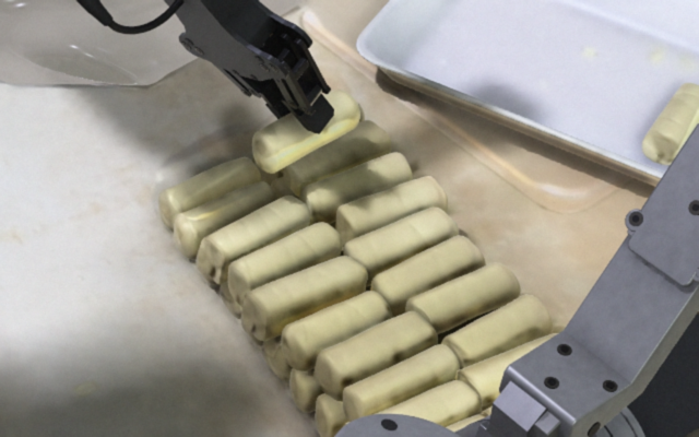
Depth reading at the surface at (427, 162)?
Around 1.30 meters
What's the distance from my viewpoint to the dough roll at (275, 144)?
Around 1.18 meters
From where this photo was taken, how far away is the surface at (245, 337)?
Around 1.19 meters
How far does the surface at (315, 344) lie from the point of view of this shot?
Around 1.13 meters
